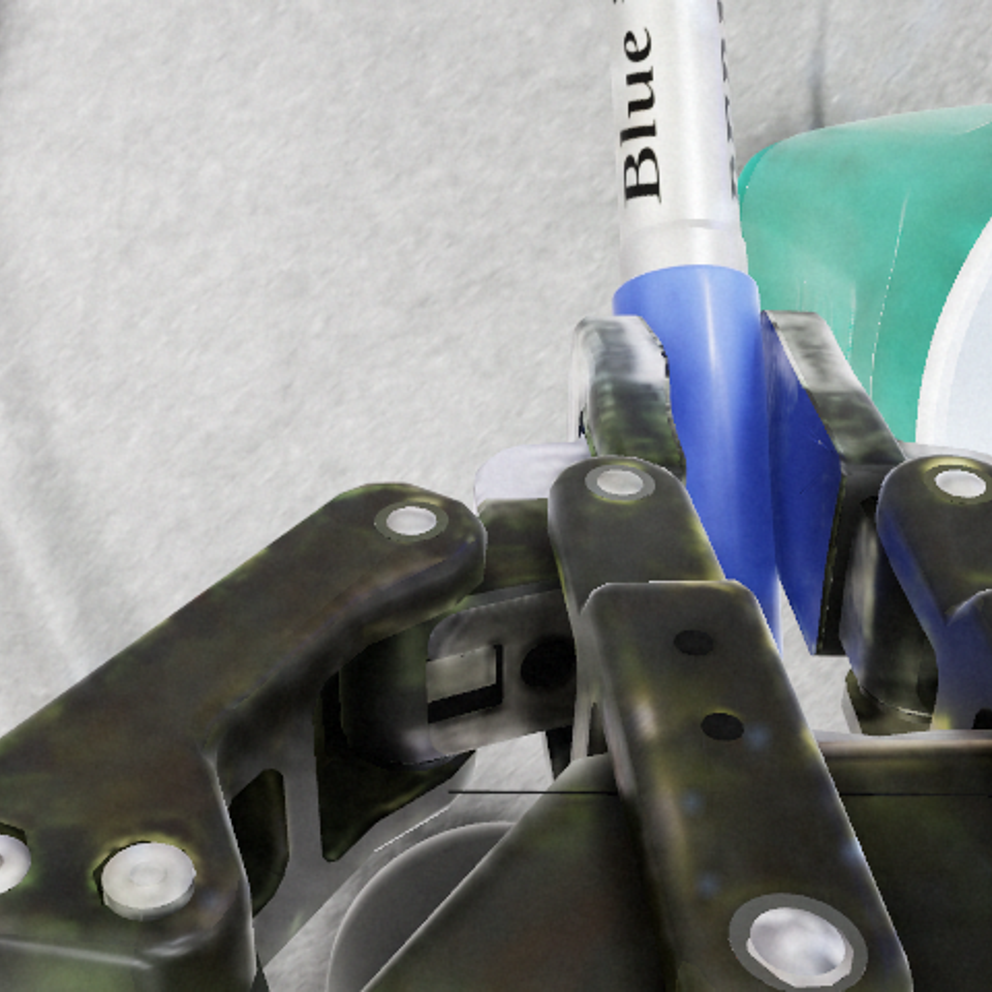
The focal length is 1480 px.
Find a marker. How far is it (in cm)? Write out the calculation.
Location: (693, 106)
Edge pixels: (615, 142), (733, 137)
Apparent size = √((733 - 615)² + (142 - 137)²) = 118 px
Physical size ≈ 1.4 cm
Depth = focal length × physical size / apparent size = 1480 × 1.4 / 118 = 17.6 cm
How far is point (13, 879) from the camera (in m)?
0.09
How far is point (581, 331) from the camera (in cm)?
16.3
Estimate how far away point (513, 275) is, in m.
0.32
